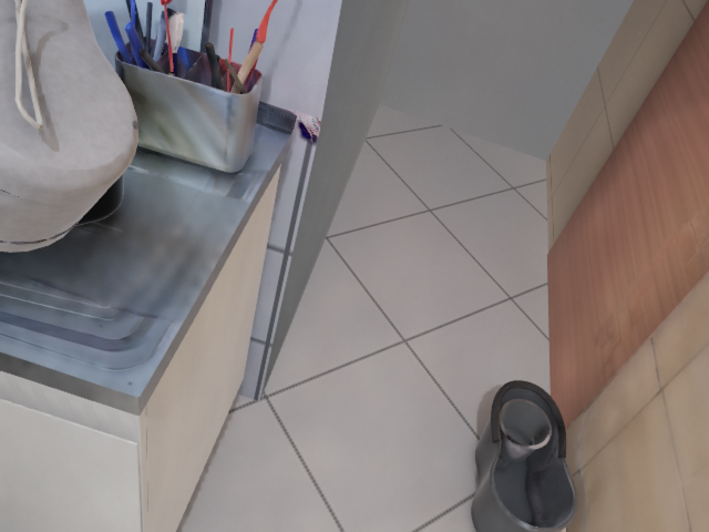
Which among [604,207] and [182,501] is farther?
[604,207]

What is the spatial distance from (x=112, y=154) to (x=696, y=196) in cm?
135.4

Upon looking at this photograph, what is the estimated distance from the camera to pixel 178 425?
0.883 meters

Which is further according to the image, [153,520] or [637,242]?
[637,242]

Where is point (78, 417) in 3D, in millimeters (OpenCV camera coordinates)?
(-315, 172, 692)

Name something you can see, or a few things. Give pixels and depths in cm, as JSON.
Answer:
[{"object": "red utensil", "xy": [255, 48], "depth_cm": 79.2}, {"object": "dark grey container", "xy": [510, 453], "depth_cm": 148.3}, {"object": "blue utensil", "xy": [112, 27], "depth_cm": 77.0}, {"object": "dark utensil", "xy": [212, 63], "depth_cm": 74.5}]

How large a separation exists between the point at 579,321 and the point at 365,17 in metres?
1.089

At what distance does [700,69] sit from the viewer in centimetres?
152.6

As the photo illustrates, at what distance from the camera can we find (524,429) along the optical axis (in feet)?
5.129

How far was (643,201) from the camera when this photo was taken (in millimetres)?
1609

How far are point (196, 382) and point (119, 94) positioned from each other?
0.635 metres

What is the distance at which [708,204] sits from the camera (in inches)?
50.72

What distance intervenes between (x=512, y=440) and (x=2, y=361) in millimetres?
1152

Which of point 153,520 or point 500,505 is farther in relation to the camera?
point 500,505

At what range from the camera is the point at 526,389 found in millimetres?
1572

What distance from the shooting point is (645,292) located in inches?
56.58

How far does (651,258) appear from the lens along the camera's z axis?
1.458 meters

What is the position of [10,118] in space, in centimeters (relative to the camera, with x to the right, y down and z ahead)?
(-16.9, -7.3, 29.9)
